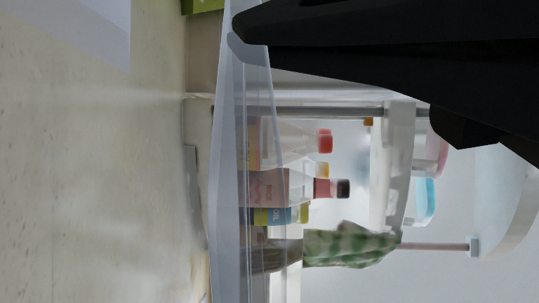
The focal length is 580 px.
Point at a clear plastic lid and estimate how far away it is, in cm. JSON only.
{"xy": [256, 214], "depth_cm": 7.5}
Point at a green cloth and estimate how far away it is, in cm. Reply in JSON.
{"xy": [352, 249], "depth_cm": 93.8}
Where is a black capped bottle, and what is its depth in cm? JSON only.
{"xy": [318, 187], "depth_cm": 92.5}
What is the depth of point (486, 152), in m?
1.029
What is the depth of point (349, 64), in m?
0.128
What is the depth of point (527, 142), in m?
0.184
